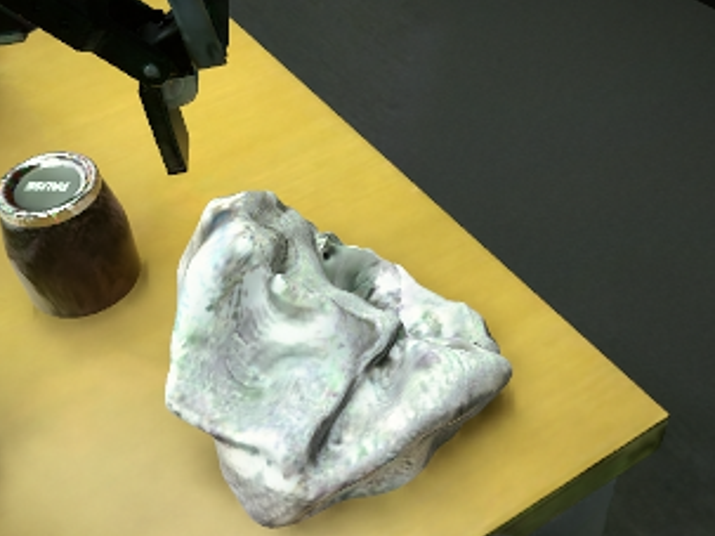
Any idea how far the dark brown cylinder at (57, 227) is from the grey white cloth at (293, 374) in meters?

0.15

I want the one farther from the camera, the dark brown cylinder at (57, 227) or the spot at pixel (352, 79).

spot at pixel (352, 79)

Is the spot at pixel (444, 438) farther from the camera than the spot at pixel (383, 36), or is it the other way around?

spot at pixel (383, 36)

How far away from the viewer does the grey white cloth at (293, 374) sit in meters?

0.41

